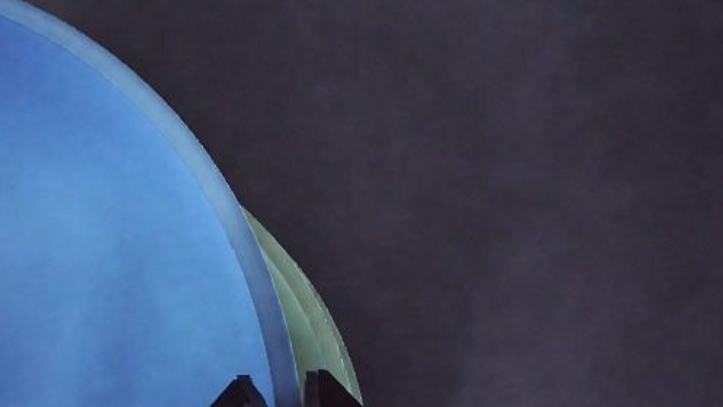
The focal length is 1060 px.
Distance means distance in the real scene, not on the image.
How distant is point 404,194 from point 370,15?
0.050 metres

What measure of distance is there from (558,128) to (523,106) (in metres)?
0.011

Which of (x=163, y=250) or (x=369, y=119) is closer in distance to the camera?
(x=163, y=250)

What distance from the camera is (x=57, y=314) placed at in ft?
0.591

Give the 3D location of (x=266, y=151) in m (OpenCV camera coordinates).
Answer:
(-0.025, -0.014, 0.280)

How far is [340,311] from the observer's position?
26.9cm

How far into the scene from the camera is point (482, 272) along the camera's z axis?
26.8cm

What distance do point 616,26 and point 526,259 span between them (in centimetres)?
6.6

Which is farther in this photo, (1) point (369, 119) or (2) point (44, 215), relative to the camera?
(1) point (369, 119)

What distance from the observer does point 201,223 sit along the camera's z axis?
0.150 meters

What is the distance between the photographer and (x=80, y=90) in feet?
0.485

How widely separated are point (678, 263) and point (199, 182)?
0.555ft

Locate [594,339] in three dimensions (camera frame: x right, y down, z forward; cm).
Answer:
(5.7, 3.3, 26.2)

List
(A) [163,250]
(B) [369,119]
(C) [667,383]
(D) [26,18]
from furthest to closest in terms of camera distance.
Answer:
(B) [369,119]
(C) [667,383]
(A) [163,250]
(D) [26,18]

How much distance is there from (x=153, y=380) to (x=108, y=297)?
0.053 feet

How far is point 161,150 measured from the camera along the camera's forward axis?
0.142 meters

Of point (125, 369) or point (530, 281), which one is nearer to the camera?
point (125, 369)

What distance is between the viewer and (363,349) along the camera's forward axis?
0.267 metres

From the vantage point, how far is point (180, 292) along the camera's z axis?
16.9 centimetres

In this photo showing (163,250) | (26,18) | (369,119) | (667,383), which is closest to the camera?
(26,18)

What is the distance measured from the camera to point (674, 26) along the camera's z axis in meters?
0.278

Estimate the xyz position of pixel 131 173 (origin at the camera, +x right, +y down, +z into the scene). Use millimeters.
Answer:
(-35, -5, 161)

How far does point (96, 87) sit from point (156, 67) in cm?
15.0
